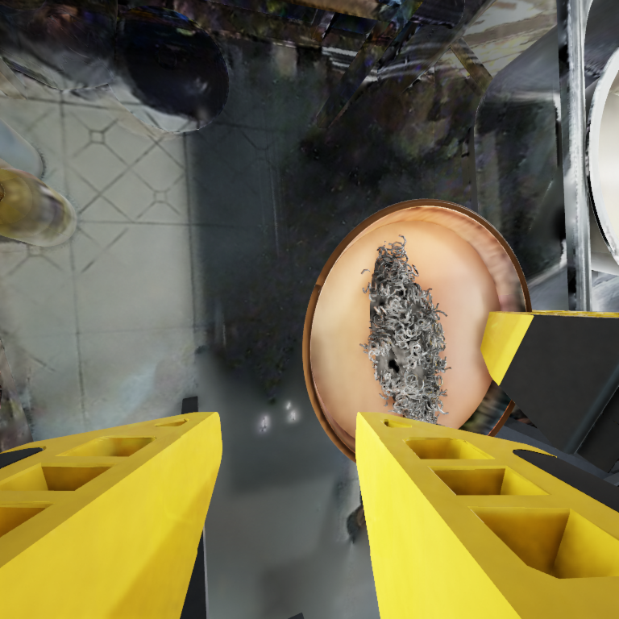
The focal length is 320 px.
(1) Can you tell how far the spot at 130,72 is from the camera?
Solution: 30.5 in
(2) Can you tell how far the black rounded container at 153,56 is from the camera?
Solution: 30.7 in
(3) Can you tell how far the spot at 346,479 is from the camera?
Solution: 45.8 in
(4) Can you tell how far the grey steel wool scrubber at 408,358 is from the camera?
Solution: 5.4 in
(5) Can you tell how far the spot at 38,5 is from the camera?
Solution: 27.1 in
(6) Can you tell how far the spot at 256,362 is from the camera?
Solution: 40.4 in
